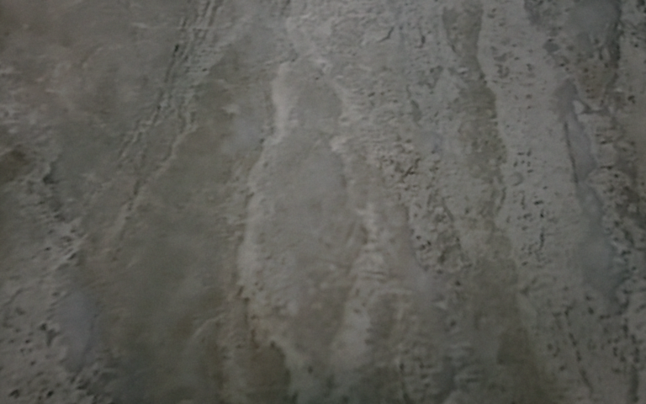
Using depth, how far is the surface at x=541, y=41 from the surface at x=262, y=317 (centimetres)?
About 11.8 centimeters, straight-line.

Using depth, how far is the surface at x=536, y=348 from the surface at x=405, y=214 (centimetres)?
About 4.7 centimeters, straight-line.

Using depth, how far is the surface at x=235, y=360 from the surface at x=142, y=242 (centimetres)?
About 4.0 centimeters, straight-line.

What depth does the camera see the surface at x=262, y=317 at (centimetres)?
13.1 centimeters.

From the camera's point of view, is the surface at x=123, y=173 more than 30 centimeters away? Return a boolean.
false

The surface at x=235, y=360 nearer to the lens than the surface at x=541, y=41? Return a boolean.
true

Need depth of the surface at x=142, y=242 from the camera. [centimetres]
Its depth is about 13.7 centimeters.

